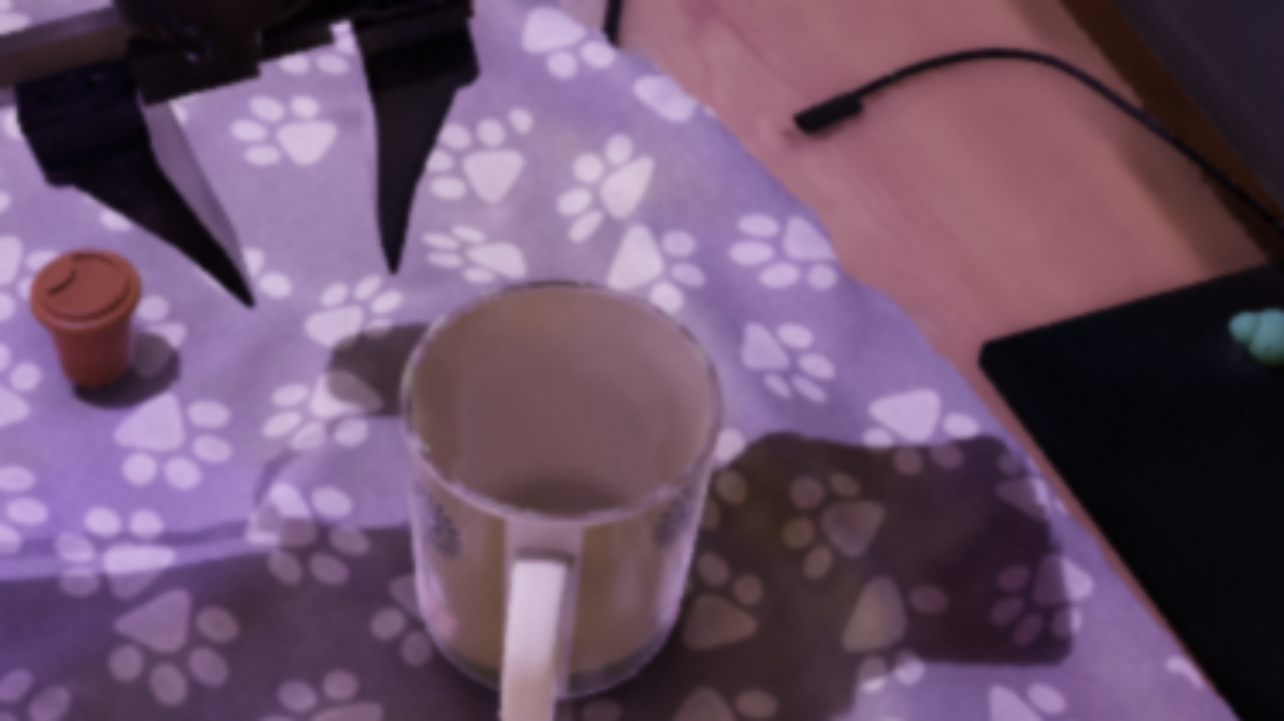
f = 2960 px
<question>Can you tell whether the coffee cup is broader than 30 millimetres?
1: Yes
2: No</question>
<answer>1: Yes</answer>
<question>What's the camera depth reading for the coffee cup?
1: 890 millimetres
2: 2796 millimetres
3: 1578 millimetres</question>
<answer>1: 890 millimetres</answer>
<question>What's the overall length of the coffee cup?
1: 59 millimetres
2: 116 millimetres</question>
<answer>2: 116 millimetres</answer>
